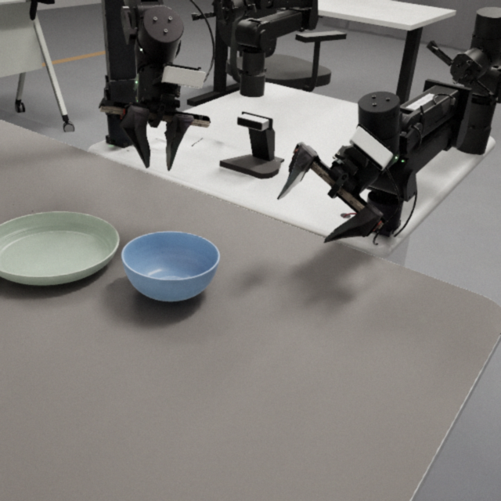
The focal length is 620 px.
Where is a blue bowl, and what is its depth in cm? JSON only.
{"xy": [179, 254], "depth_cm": 92.2}
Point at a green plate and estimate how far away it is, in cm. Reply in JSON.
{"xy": [60, 243], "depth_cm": 96.7}
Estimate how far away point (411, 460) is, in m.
0.64
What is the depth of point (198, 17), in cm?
151.4
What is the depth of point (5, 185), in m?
1.15
